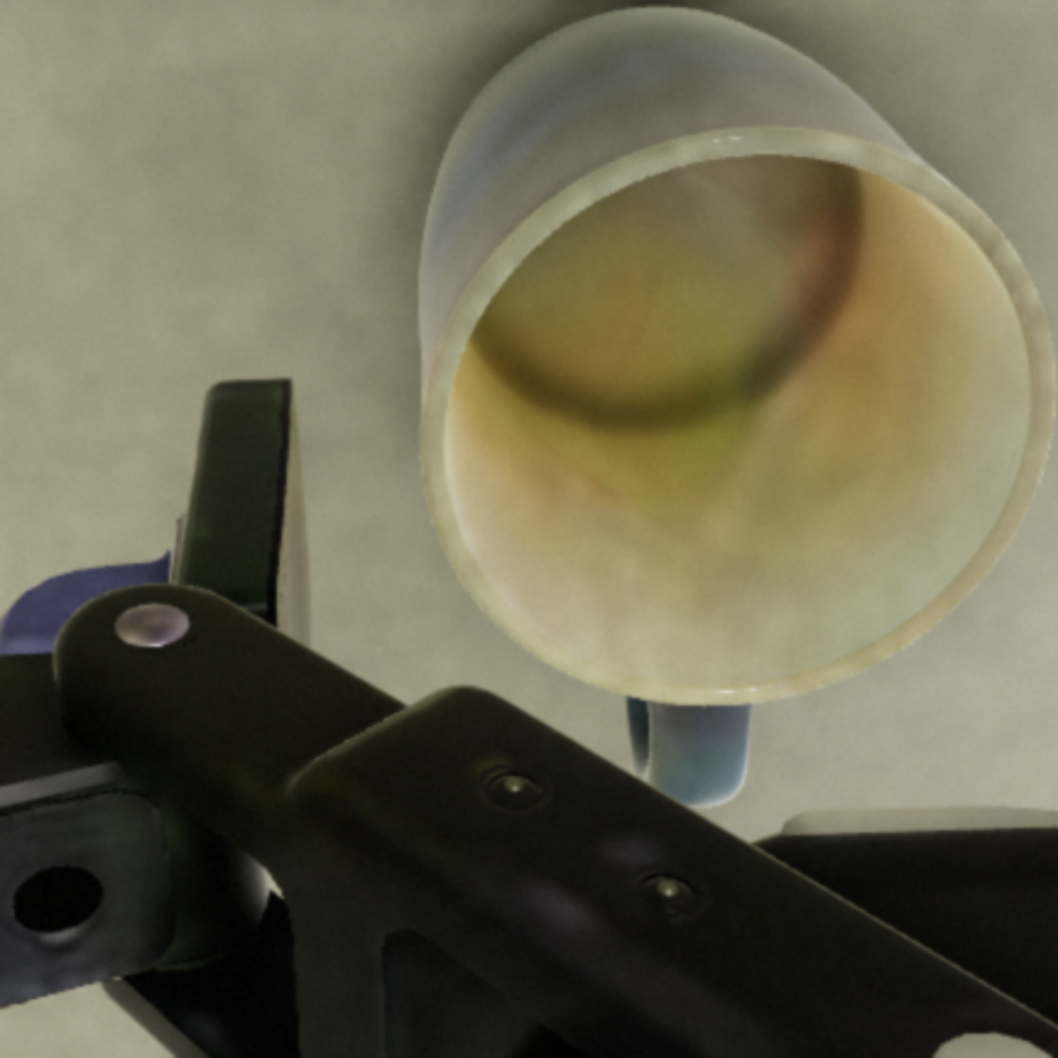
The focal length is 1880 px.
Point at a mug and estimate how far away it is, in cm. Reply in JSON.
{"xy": [652, 204], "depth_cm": 23.2}
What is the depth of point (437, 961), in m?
0.095
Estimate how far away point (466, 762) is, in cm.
9.1
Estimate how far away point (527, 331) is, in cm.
24.0
